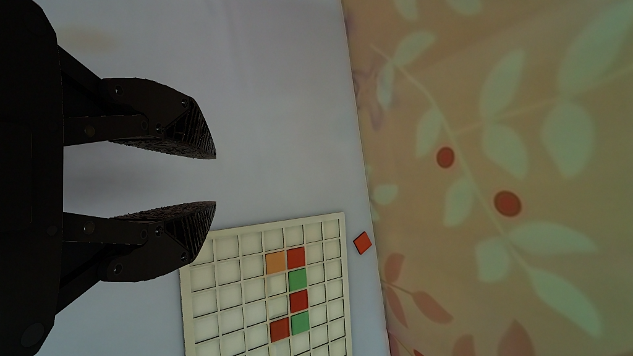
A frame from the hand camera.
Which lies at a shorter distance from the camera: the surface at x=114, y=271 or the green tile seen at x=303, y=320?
the surface at x=114, y=271
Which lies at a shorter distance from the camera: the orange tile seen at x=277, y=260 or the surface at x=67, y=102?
the surface at x=67, y=102
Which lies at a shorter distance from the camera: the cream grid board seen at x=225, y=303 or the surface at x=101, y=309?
the surface at x=101, y=309
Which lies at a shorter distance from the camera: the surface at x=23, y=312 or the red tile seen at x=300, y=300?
the surface at x=23, y=312
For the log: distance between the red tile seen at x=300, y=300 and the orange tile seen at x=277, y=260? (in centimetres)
approx. 6.5cm
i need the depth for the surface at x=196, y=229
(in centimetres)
approx. 15.6cm
